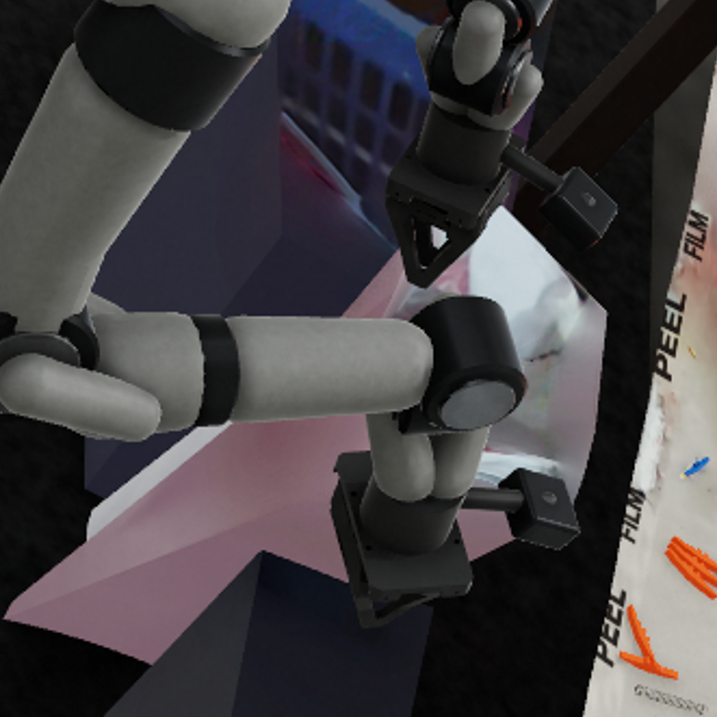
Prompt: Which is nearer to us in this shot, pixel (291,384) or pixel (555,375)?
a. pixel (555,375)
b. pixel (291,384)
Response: b

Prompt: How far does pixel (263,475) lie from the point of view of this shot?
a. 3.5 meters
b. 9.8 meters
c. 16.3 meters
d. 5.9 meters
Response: a

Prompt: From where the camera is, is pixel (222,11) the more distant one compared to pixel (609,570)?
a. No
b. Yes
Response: a

